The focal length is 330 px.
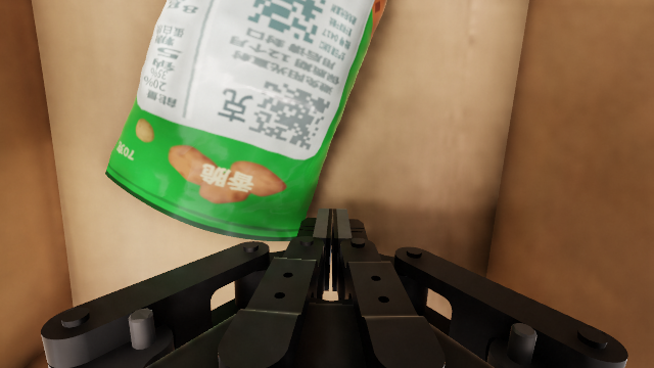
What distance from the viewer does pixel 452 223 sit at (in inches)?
7.12

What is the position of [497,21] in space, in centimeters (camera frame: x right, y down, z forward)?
(8.2, -7.8, 15.9)

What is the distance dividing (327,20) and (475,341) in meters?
0.121

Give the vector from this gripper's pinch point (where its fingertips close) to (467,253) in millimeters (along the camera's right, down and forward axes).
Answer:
(76, 16, 32)

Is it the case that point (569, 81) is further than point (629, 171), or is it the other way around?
point (569, 81)

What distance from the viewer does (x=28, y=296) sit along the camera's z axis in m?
0.170

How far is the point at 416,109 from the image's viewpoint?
0.553 feet

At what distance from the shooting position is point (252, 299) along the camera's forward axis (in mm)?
73

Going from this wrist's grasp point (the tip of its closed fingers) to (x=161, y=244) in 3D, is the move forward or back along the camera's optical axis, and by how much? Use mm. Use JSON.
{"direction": "forward", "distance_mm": 35}

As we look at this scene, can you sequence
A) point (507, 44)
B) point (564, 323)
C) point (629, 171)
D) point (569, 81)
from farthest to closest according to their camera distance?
point (507, 44), point (569, 81), point (629, 171), point (564, 323)

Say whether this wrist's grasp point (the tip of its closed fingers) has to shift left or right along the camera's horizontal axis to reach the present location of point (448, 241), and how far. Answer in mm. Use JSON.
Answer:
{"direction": "right", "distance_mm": 65}

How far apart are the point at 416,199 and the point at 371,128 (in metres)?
0.046

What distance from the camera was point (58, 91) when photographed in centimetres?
17.1

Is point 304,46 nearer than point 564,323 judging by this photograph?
No

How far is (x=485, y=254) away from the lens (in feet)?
0.605

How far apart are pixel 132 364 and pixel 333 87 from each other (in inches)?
4.47

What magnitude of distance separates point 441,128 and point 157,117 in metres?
0.136

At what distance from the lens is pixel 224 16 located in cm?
12.7

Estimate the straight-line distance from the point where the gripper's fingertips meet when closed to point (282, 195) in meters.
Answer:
0.030

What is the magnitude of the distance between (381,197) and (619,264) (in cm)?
9.9

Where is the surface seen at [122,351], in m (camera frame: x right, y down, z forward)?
(-0.046, 0.037, 0.074)

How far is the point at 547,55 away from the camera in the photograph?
0.142 meters

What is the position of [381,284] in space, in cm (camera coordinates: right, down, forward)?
(1.3, 2.5, 8.0)

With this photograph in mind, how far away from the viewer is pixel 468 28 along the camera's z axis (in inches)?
6.28

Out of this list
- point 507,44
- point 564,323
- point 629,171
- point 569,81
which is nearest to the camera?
point 564,323

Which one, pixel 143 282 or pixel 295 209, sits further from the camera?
pixel 295 209

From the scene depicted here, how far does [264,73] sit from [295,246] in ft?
0.228
